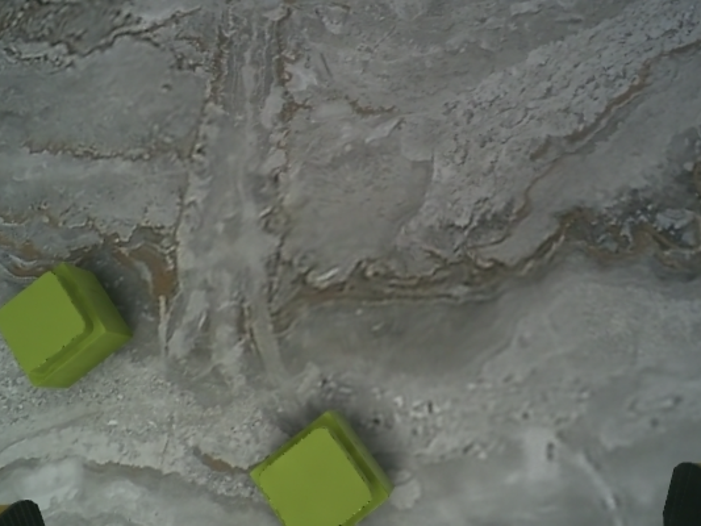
Find which of the surface at (618,388) and the surface at (339,74) lies farther from the camera.

surface at (339,74)

I'm wondering how far the surface at (100,468) is from the surface at (350,21). Answer in centimeters. Just the number.

19.3

I wonder if the surface at (350,21) is further away from the camera than the surface at (581,384). (Y/N)

Y

distance from camera to the surface at (606,116), in centimeters? Just the number.

21.9

